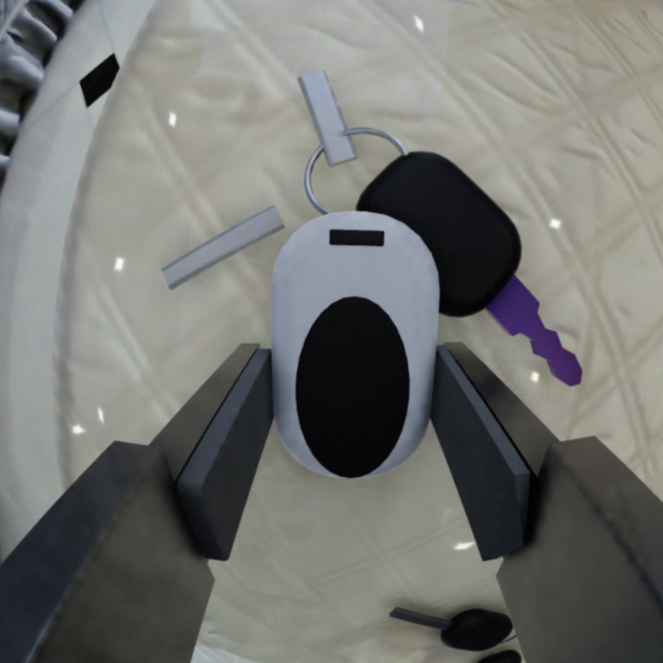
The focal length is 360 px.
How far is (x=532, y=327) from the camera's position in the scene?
0.070 meters

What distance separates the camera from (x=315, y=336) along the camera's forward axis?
6.5cm

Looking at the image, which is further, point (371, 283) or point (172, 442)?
point (371, 283)

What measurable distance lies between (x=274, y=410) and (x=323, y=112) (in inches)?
2.61

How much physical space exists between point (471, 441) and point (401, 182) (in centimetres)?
5.0

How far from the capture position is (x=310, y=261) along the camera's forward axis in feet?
0.208

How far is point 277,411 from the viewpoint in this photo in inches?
2.77

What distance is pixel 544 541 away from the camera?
2.8 cm

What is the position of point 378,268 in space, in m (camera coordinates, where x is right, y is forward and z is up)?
(0.008, 0.063, 0.011)

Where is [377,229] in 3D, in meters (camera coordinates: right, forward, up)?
(0.008, 0.062, 0.018)

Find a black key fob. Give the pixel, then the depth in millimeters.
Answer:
(476, 625), 107 millimeters

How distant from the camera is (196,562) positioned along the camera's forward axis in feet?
0.116

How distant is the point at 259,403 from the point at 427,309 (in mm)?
35

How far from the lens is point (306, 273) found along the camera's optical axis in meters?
0.064

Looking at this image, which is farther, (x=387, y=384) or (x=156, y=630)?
(x=387, y=384)

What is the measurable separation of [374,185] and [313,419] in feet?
0.158

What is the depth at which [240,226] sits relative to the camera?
0.075 meters

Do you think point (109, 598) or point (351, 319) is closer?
point (109, 598)
